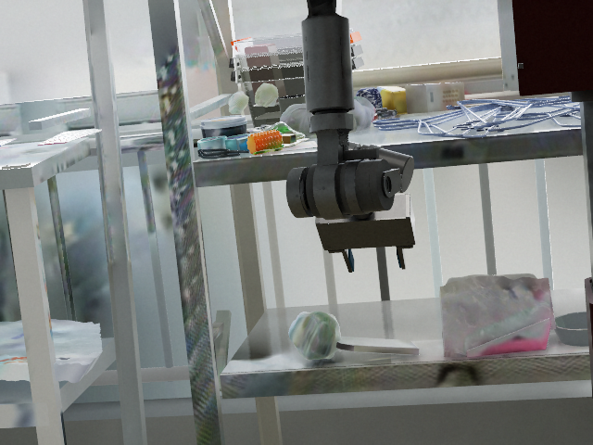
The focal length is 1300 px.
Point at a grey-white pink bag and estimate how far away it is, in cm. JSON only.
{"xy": [473, 311], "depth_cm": 249.2}
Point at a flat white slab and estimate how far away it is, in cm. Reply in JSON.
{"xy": [366, 345], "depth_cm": 252.2}
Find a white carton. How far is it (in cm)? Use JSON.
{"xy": [422, 94], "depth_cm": 284.1}
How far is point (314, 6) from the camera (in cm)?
159.4
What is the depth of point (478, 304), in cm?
249.5
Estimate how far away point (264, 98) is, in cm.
273.9
